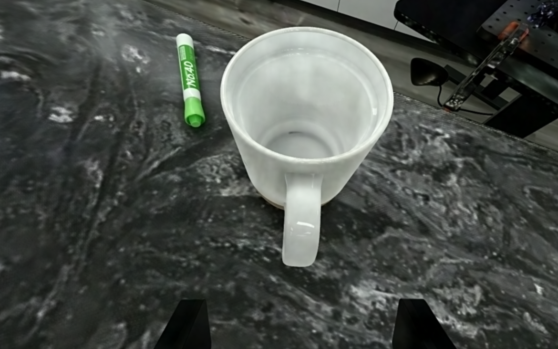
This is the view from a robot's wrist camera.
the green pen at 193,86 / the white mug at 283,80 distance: 0.125 meters
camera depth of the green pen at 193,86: 0.245 meters
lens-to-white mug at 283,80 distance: 0.163 meters
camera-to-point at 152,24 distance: 0.306 meters
